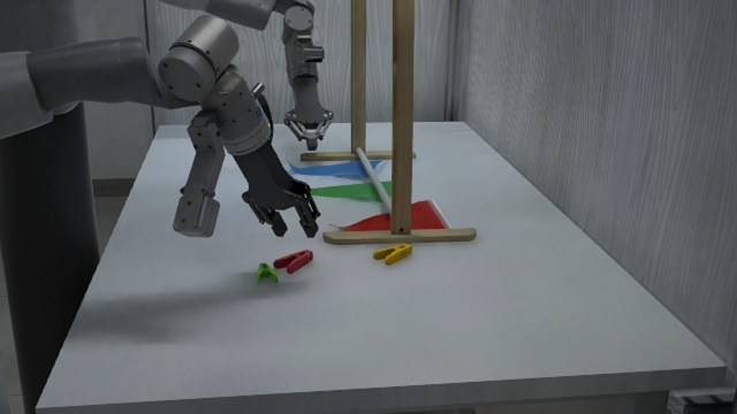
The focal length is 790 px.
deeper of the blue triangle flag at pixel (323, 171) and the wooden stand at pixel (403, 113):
The blue triangle flag
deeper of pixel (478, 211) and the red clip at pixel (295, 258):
Pixel (478, 211)
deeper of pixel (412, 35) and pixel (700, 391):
Pixel (412, 35)
